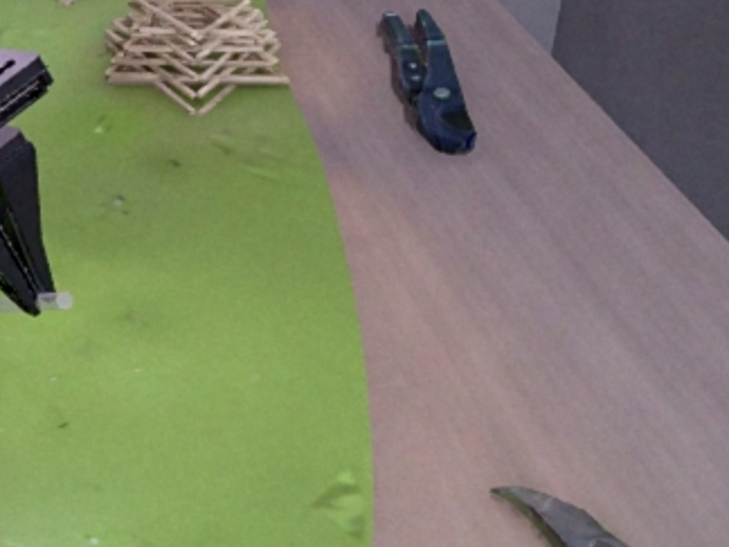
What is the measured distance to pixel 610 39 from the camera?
2.493 metres

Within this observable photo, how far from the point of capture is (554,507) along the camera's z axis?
74.4cm

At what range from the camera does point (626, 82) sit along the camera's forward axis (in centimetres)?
244.3

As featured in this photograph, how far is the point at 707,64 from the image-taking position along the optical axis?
7.190ft

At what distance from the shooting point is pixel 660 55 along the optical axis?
7.641 ft
